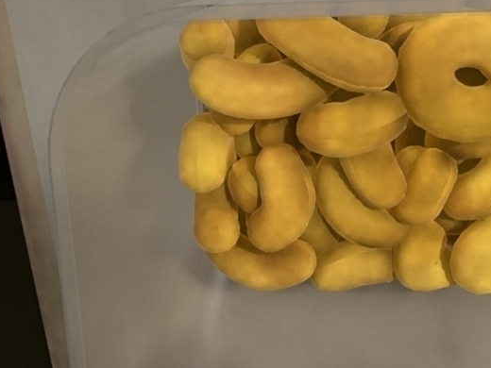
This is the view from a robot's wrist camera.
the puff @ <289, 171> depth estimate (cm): 24.9
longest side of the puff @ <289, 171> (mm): 30
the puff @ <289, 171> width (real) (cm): 1.5
